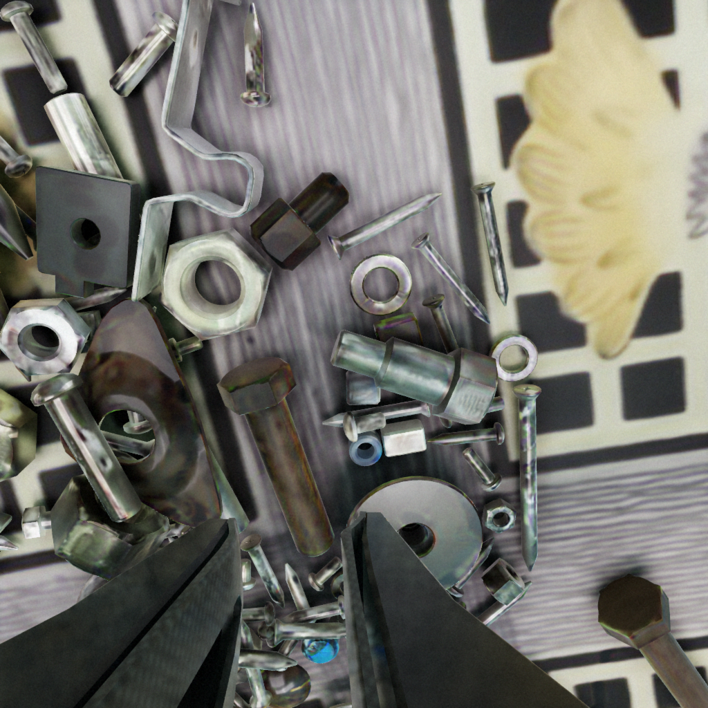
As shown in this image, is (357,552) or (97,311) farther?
(97,311)

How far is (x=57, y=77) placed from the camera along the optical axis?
0.347 feet

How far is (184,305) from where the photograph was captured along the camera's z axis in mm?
112

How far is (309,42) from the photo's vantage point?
11.0 centimetres

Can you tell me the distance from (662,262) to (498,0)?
0.06m

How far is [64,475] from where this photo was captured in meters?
0.13

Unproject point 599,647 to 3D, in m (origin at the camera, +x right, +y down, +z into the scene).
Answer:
(0.067, 0.080, 0.155)

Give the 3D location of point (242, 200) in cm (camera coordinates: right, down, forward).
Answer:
(-2.3, -3.1, 11.7)

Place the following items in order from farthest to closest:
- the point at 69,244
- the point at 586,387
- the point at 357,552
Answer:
1. the point at 586,387
2. the point at 69,244
3. the point at 357,552

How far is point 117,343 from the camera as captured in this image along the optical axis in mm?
115

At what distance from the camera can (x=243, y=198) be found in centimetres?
11.7

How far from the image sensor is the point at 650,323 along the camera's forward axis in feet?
0.42

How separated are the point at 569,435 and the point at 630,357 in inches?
0.89

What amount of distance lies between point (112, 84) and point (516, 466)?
11.8 centimetres

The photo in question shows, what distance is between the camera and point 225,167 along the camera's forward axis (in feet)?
0.38

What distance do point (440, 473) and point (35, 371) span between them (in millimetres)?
91

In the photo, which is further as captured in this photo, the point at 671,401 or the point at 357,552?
the point at 671,401
